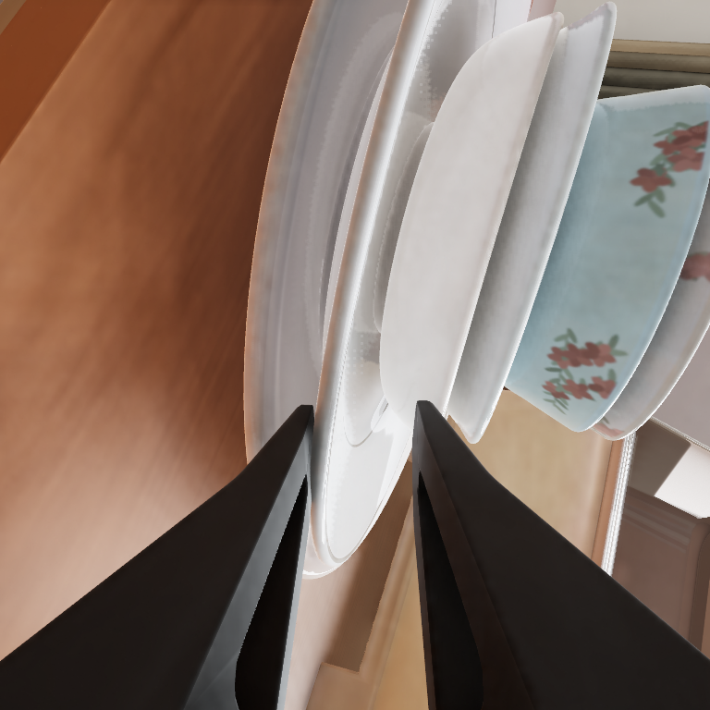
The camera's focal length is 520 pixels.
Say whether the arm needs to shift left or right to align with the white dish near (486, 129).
right

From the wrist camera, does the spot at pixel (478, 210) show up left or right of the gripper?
right

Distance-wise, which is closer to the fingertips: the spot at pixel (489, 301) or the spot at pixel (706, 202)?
spot at pixel (489, 301)

